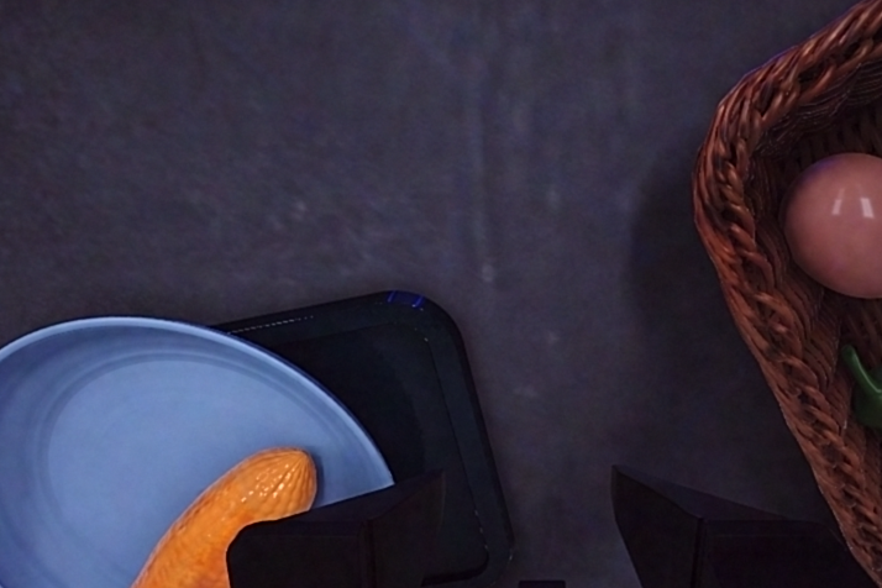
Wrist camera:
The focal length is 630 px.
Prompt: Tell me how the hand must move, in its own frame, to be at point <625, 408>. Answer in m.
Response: Right: 0.045 m / down: 0.012 m / forward: 0.085 m.

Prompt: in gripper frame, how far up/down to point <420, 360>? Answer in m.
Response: Up: 0.014 m.

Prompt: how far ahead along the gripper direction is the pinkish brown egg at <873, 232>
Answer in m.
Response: 0.021 m.

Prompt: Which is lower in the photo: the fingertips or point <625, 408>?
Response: The fingertips.

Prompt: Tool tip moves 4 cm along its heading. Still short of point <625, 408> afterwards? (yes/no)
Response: Yes.

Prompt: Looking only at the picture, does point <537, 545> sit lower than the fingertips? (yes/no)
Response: Yes.

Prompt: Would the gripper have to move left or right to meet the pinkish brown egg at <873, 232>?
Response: Right.

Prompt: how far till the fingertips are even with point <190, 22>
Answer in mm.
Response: 72 mm.

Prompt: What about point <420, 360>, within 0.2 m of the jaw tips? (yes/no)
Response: Yes.

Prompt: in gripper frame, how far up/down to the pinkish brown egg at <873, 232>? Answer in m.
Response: Up: 0.076 m.

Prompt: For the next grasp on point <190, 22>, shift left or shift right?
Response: Left.

